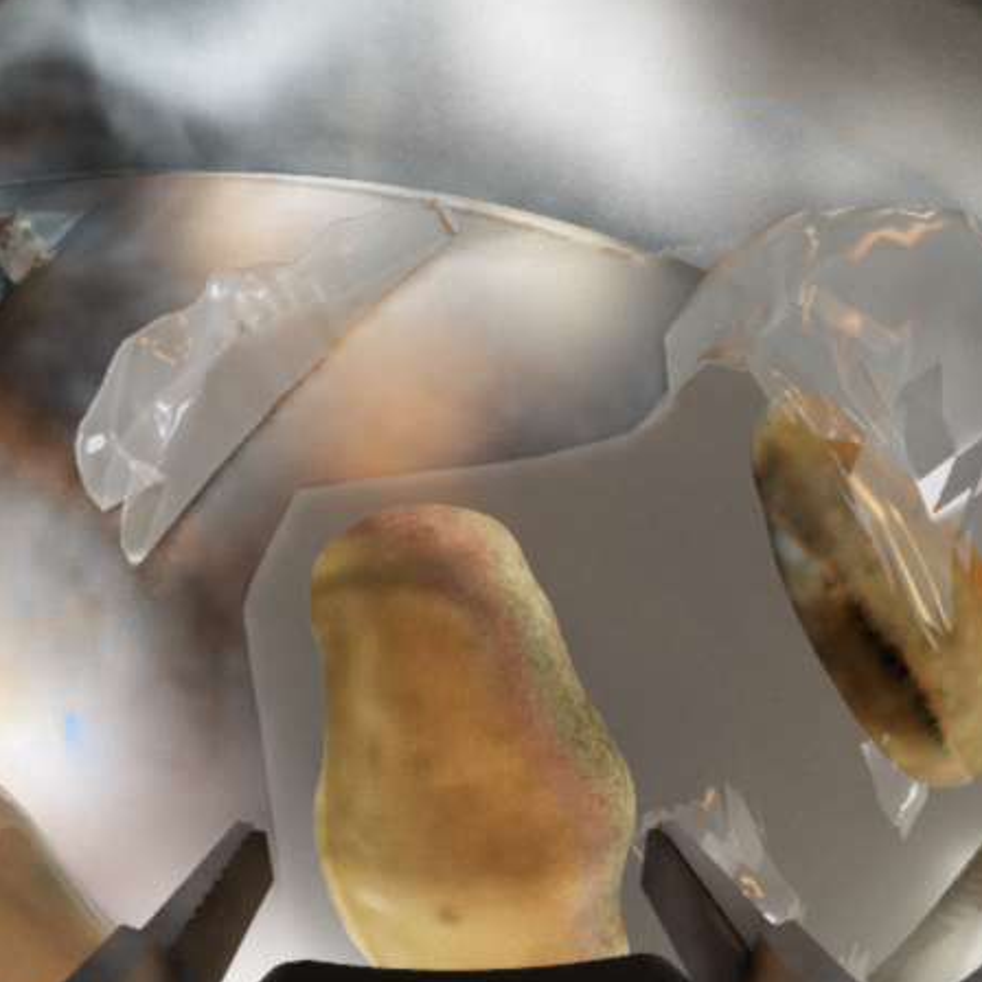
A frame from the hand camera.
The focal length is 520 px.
<question>how far do my fingers have to go to hit the spot at pixel (660, 327), each way
(A) right 0.071 meters, then down 0.139 meters, then forward 0.067 meters
(B) left 0.071 meters, then up 0.139 meters, then forward 0.067 meters
(C) right 0.071 meters, then up 0.139 meters, then forward 0.067 meters
(D) left 0.071 meters, then down 0.139 meters, then forward 0.067 meters</question>
<answer>(C)</answer>
<question>Does the clear plastic scrap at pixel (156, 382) lie left or right of the jaws?
(A) left
(B) right</question>
<answer>(A)</answer>
<question>alignment move for the spot at pixel (134, 294)?
(A) left 0.141 meters, then up 0.172 meters
(B) right 0.141 meters, then down 0.172 meters
(C) right 0.141 meters, then up 0.172 meters
(D) left 0.141 meters, then down 0.172 meters</question>
<answer>(A)</answer>
